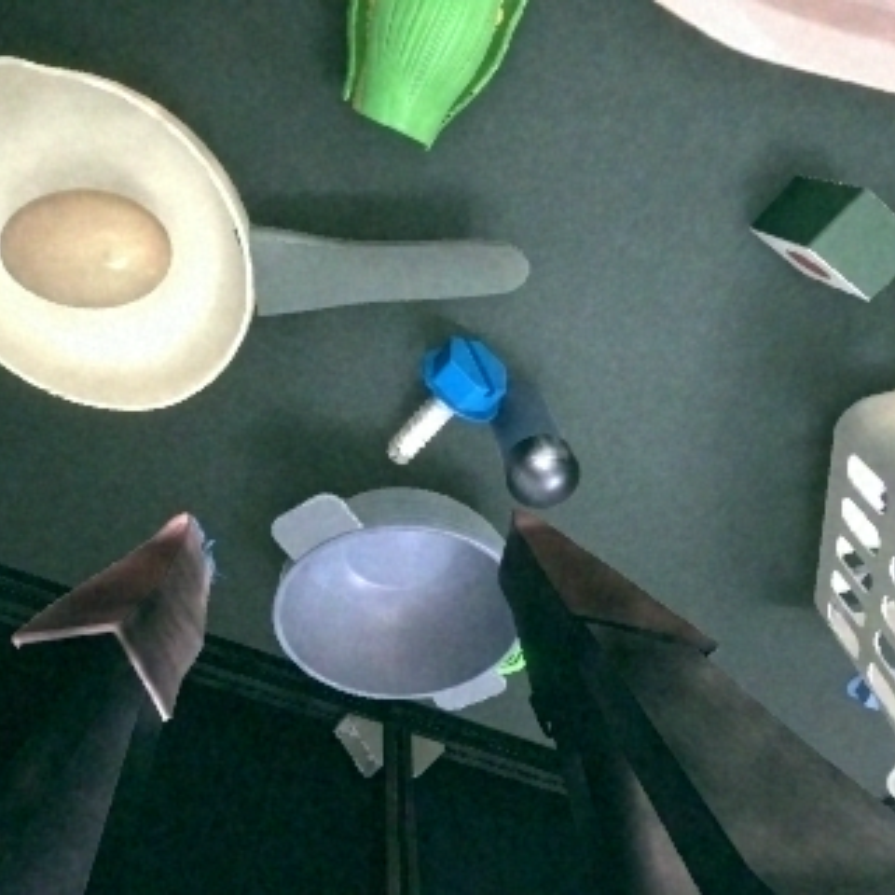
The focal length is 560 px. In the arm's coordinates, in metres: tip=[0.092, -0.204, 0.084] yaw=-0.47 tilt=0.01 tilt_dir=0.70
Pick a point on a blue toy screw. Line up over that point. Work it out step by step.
Blue toy screw: at (451, 376)
Going straight down, the gripper lands at: (372, 283)
Offset right in the picture ≈ 0.032 m
Offset up in the picture ≈ -0.028 m
Picture right, in the arm's axes = (cos(yaw), sin(yaw)) = (cos(-0.47), sin(-0.47)) = (0.892, -0.453)
Picture up, in the arm's axes = (-sin(yaw), cos(yaw)) = (0.453, 0.892)
Move = offset right * picture right + offset up * picture up = 0.032 * (0.892, -0.453) + (-0.028) * (0.453, 0.892) = (0.016, -0.039) m
Goal = tip + move = (0.092, -0.204) + (0.016, -0.039) = (0.108, -0.243) m
Distance to move = sqrt(0.016^2 + (-0.039)^2) = 0.042 m
Already lined up (within 0.02 m)? 0.042 >= 0.02, so no
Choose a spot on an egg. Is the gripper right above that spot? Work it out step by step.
Egg: at (57, 227)
Going straight down, the gripper lands at: (372, 283)
Offset right in the picture ≈ -0.101 m
Offset up in the picture ≈ 0.029 m
Picture right, in the arm's axes = (cos(yaw), sin(yaw)) = (cos(-0.47), sin(-0.47)) = (0.892, -0.453)
Picture up, in the arm's axes = (-sin(yaw), cos(yaw)) = (0.453, 0.892)
Move = offset right * picture right + offset up * picture up = -0.101 * (0.892, -0.453) + 0.029 * (0.453, 0.892) = (-0.077, 0.072) m
Goal = tip + move = (0.092, -0.204) + (-0.077, 0.072) = (0.015, -0.132) m
Distance to move = sqrt((-0.077)^2 + 0.072^2) = 0.105 m
Lined up (within 0.02 m)? 0.105 >= 0.02, so no
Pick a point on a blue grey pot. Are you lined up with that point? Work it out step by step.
Blue grey pot: at (440, 627)
Going straight down, the gripper lands at: (372, 283)
Offset right in the picture ≈ 0.037 m
Offset up in the picture ≈ -0.188 m
Picture right, in the arm's axes = (cos(yaw), sin(yaw)) = (cos(-0.47), sin(-0.47)) = (0.892, -0.453)
Picture up, in the arm's axes = (-sin(yaw), cos(yaw)) = (0.453, 0.892)
Move = offset right * picture right + offset up * picture up = 0.037 * (0.892, -0.453) + (-0.188) * (0.453, 0.892) = (-0.052, -0.184) m
Goal = tip + move = (0.092, -0.204) + (-0.052, -0.184) = (0.040, -0.388) m
Distance to move = sqrt((-0.052)^2 + (-0.184)^2) = 0.191 m
Lined up (within 0.02 m)? 0.191 >= 0.02, so no
